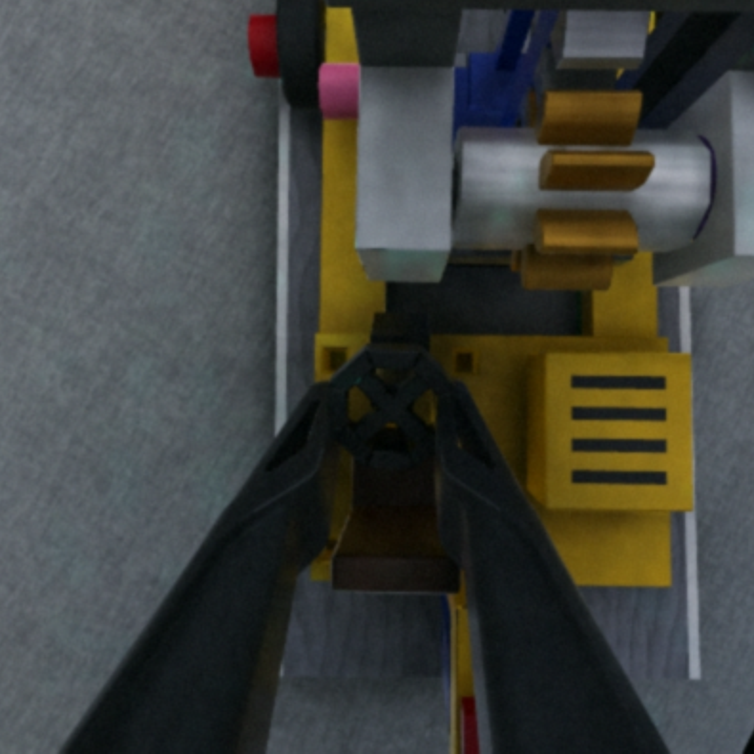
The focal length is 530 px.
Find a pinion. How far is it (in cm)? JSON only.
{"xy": [564, 212], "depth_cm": 5.7}
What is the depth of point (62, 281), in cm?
16.0
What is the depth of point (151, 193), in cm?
16.1
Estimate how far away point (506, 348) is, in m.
0.118
